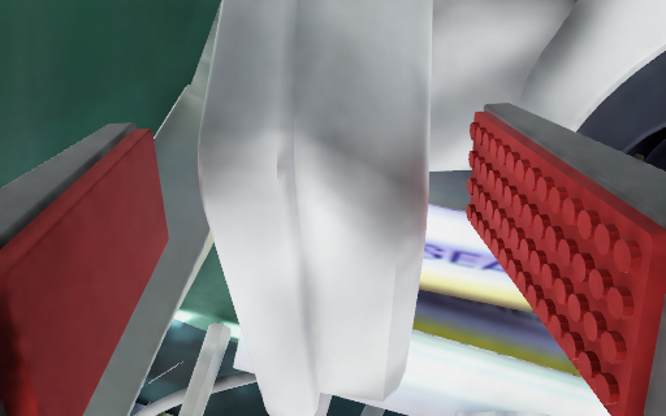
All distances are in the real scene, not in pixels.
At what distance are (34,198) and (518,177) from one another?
61 millimetres

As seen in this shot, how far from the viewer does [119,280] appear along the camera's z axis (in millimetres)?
80

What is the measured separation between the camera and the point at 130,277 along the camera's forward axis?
0.085 metres

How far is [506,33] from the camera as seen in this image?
0.150m

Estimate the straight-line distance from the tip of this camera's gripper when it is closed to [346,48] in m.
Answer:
0.025

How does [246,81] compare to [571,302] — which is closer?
[571,302]

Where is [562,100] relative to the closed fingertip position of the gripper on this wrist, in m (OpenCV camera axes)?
(0.059, -0.020, 0.034)

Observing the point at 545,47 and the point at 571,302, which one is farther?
the point at 545,47

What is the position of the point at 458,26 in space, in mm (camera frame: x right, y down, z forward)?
(32, -46, 149)

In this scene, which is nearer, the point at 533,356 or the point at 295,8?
the point at 295,8

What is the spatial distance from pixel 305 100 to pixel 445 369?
229 millimetres

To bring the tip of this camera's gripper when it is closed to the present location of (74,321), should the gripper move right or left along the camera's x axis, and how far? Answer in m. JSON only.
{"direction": "left", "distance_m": 0.025}

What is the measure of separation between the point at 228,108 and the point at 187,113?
0.177 m

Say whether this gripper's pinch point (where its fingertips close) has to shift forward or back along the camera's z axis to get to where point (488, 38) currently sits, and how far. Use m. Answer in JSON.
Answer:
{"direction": "forward", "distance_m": 0.043}

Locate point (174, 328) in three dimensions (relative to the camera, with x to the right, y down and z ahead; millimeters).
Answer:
(-117, 89, 438)

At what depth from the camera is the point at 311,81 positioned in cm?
10.3

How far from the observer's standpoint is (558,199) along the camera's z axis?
0.069 metres

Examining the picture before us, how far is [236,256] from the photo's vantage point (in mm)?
100

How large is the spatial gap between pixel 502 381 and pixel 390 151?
22.8 centimetres

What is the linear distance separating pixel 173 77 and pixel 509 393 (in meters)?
0.227

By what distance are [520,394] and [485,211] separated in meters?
0.232

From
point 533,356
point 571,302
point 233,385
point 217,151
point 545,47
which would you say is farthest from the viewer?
point 233,385

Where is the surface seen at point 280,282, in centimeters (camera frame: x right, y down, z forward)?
(-1.0, 1.4, 10.6)

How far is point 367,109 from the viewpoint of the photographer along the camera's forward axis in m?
0.106

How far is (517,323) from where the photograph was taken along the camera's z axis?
292 mm

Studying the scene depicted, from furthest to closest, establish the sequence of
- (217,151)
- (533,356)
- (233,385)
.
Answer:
(233,385) → (533,356) → (217,151)

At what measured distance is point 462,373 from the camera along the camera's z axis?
296mm
